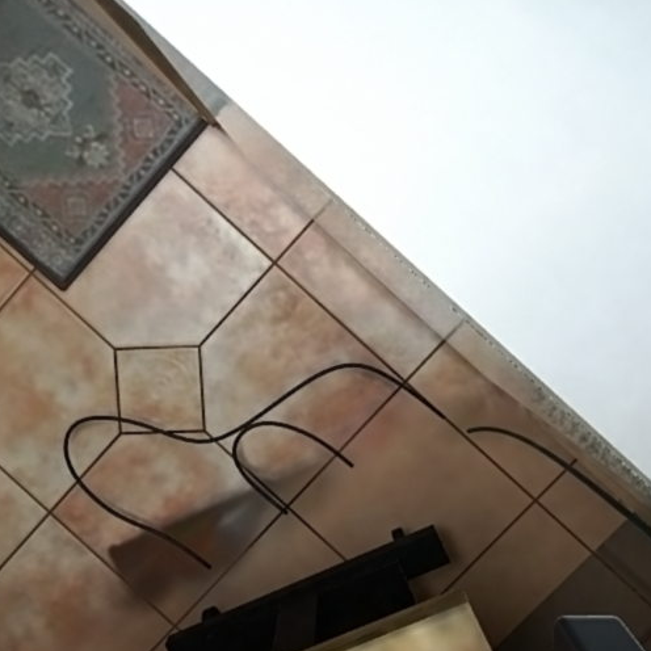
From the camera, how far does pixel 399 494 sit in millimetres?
1285

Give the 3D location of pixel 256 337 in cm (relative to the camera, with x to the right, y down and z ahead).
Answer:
(-14.4, 2.6, 126.0)

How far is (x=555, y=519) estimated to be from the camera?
1.281m

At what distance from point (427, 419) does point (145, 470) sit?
0.607 meters

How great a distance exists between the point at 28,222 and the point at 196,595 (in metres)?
0.871

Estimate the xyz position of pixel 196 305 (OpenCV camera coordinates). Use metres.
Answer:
(-0.270, -0.043, 1.256)

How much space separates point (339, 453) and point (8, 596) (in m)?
0.803

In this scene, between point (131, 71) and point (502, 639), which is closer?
point (131, 71)

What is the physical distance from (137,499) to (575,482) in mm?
917

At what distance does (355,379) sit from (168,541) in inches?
21.00

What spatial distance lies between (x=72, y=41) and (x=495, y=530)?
4.357 feet

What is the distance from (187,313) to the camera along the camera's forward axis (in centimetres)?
125.8

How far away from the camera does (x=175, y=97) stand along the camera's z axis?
1.209 meters

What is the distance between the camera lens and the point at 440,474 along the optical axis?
50.32 inches

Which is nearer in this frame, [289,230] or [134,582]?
[289,230]

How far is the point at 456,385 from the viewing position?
4.131 ft

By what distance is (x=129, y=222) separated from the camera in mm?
1243

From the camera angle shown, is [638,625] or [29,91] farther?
[638,625]

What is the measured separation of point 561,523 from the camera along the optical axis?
4.203 feet

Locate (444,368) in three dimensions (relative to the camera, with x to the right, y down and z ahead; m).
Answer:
(0.242, 0.087, 1.256)

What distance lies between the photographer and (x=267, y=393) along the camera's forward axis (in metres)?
1.271
